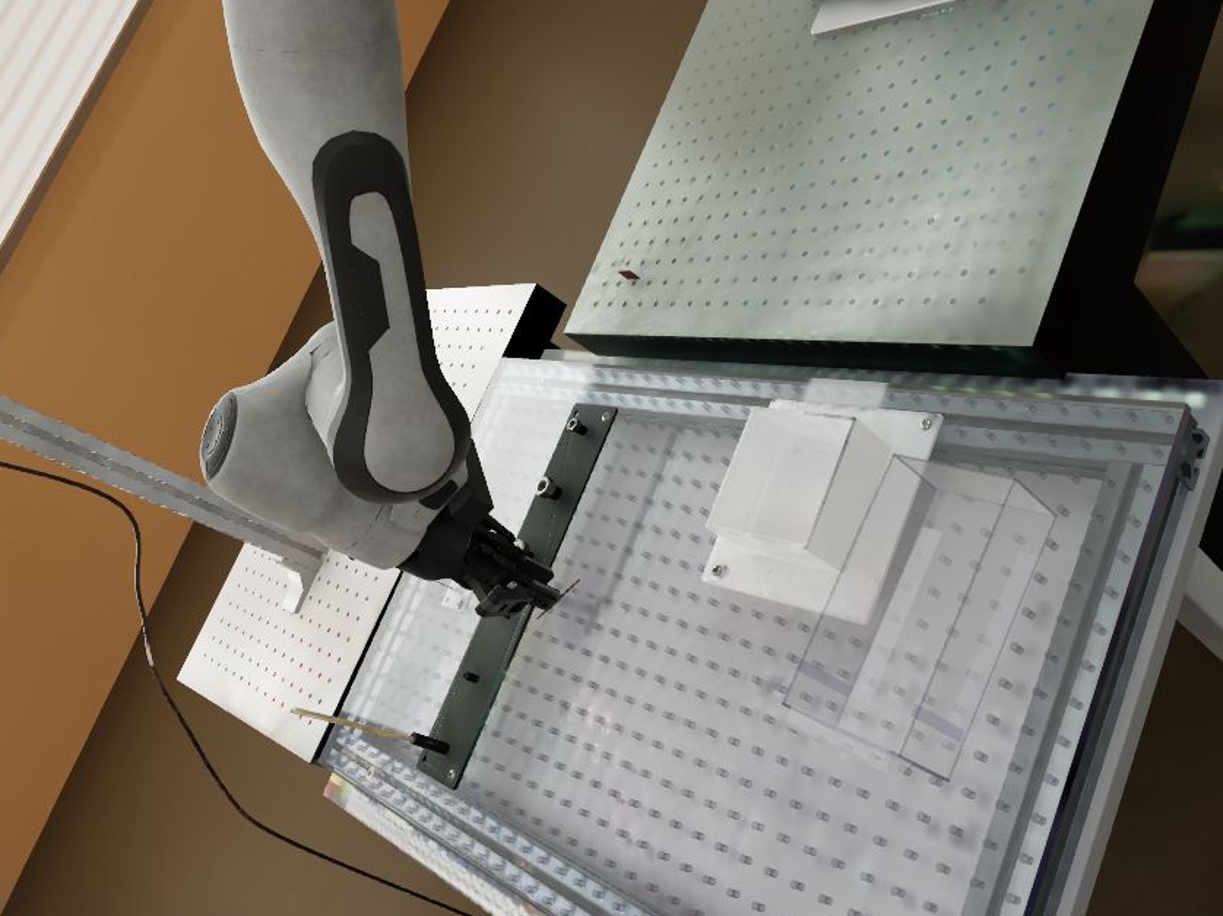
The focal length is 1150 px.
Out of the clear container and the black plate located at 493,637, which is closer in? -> the clear container
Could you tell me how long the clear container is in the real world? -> roughly 210 mm
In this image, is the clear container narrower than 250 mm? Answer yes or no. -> yes
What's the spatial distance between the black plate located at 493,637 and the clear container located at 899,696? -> roughly 463 mm
